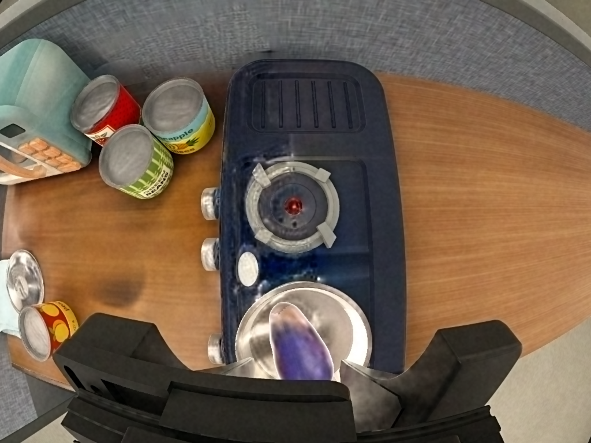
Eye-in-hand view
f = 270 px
depth to the silver metal pot lid near (25, 277)	22.2 centimeters.
closer: pixel (490, 100) or the purple toy eggplant near (291, 339)	The purple toy eggplant near (291, 339).
pixel (513, 284) range from camera	26.6 centimeters.
nearer the camera, pixel (332, 159) or pixel (543, 236)	Pixel (332, 159).
pixel (401, 360) depth (from camera)	20.5 centimeters.
